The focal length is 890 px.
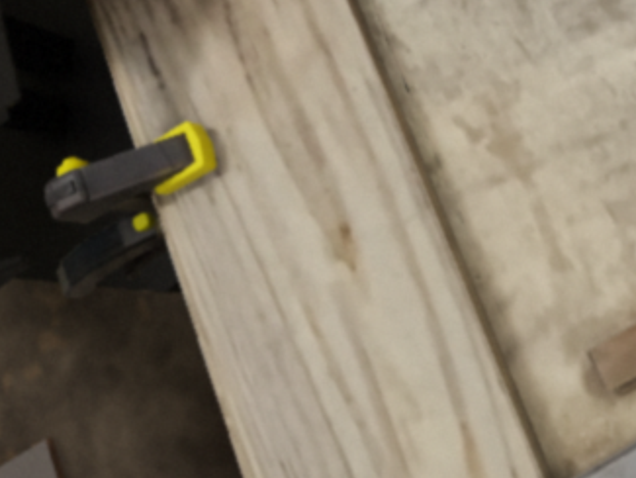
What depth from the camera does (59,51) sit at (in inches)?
54.87

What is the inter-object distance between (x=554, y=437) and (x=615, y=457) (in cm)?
3.8

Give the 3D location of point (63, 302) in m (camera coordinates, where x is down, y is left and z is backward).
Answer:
(0.118, 0.468, -1.712)

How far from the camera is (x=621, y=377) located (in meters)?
0.40

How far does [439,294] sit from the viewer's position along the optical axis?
430 mm

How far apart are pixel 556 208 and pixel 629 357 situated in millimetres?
79

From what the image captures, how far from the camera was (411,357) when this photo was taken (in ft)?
1.43

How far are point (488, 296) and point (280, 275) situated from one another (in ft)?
0.35

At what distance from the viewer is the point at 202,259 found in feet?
1.59

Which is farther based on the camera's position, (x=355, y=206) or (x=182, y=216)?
(x=182, y=216)

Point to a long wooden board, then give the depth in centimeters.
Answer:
(316, 277), 45.8 centimeters

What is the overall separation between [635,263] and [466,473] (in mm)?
128

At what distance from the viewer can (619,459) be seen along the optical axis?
15.39 inches

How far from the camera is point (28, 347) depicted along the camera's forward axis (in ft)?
5.71

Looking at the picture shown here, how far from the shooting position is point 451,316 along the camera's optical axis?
1.401ft

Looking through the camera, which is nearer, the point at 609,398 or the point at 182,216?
the point at 609,398

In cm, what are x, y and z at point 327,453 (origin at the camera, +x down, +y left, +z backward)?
(10.7, -0.6, -45.0)
